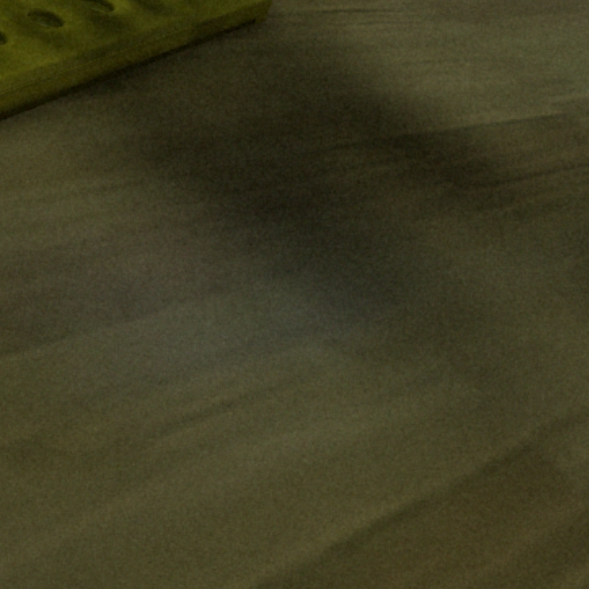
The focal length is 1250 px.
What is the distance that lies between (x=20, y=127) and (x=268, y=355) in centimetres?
11.9

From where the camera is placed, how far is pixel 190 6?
499mm

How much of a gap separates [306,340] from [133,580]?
0.111 meters

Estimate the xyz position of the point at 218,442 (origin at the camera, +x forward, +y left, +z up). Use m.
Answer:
(0.316, 0.019, -0.037)

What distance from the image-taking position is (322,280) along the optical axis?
0.393 meters

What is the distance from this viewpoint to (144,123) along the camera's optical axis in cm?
43.4

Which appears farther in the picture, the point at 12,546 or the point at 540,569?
the point at 540,569

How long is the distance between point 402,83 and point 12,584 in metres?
0.340

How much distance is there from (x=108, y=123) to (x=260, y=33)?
0.131m

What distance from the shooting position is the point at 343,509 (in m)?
0.312

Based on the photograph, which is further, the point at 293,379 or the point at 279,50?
the point at 279,50

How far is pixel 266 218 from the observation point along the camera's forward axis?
0.411 m

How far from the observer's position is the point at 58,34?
17.21 inches

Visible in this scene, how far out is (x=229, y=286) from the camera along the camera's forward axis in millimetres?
373

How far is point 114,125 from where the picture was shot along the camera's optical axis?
0.426 m

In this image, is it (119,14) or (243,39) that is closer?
(119,14)

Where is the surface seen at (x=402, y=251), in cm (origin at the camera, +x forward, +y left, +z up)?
(42.6, -3.7, 1.5)

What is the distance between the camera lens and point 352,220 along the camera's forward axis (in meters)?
0.431

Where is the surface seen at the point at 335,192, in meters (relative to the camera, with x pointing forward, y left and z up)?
(0.442, -0.014, 0.036)

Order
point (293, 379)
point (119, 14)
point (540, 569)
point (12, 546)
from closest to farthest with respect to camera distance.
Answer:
point (12, 546)
point (540, 569)
point (293, 379)
point (119, 14)

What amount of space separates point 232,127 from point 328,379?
0.447ft

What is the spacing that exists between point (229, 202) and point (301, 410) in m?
0.099

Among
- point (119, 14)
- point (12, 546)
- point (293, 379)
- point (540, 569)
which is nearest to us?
point (12, 546)
